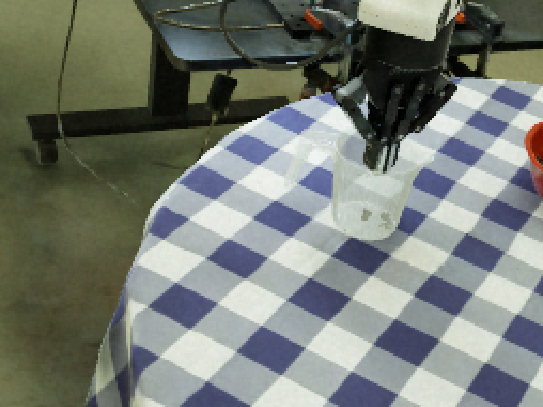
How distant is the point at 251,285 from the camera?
0.947 metres

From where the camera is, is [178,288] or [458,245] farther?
[458,245]

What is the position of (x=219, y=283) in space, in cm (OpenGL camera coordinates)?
(-4.5, -7.0, -94.4)

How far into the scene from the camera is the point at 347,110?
3.088 feet

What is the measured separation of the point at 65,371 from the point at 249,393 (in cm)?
108.4

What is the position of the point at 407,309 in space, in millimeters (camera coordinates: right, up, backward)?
(121, -94, -948)

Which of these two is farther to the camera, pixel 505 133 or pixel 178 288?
pixel 505 133

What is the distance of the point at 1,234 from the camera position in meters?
2.139

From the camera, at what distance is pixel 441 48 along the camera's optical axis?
3.003 ft

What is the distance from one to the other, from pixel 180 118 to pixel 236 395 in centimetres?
158.6

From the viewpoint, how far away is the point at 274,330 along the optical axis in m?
0.903

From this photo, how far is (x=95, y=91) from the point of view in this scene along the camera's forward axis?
2.620 m

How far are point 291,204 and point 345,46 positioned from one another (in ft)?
1.058

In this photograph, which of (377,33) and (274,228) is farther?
(274,228)

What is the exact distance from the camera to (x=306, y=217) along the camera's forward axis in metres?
1.041

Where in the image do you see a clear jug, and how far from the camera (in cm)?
(370,210), 99.4 cm

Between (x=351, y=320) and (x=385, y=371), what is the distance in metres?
0.065

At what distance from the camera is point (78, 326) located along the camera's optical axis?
6.421 feet
